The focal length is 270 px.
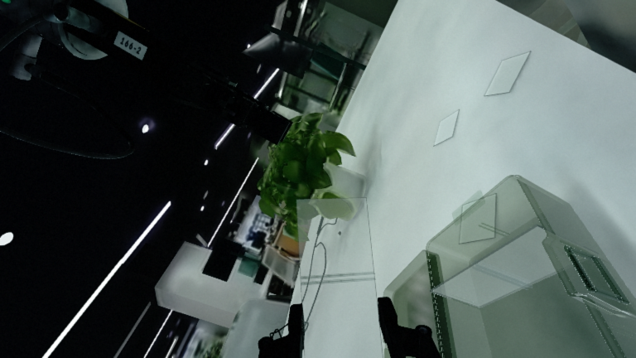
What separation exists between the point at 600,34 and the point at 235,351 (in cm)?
132.7

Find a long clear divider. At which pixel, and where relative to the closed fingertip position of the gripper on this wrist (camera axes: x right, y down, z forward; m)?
(345, 249), offset (0.004, -0.040, 0.008)

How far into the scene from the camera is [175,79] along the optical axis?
0.155 m

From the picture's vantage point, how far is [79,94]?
193 mm

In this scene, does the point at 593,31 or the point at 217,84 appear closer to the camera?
the point at 217,84

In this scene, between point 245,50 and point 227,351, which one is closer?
point 227,351

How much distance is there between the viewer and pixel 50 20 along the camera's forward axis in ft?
0.480

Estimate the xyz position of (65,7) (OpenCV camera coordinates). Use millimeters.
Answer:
(-131, -89, 140)

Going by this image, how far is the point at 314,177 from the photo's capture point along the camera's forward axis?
683 mm

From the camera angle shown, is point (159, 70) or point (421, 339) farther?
point (159, 70)

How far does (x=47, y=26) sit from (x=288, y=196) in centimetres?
55.3

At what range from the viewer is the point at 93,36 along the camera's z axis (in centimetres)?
16.9

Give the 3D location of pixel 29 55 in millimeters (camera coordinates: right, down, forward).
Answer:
(-201, -86, 187)

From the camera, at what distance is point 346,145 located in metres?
0.725

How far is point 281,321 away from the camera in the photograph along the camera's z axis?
3.752ft

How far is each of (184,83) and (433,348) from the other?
19.6 cm

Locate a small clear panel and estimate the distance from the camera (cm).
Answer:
(500,80), 33.7 cm

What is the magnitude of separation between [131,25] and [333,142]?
0.579 m

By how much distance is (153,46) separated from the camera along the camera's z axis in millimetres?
171
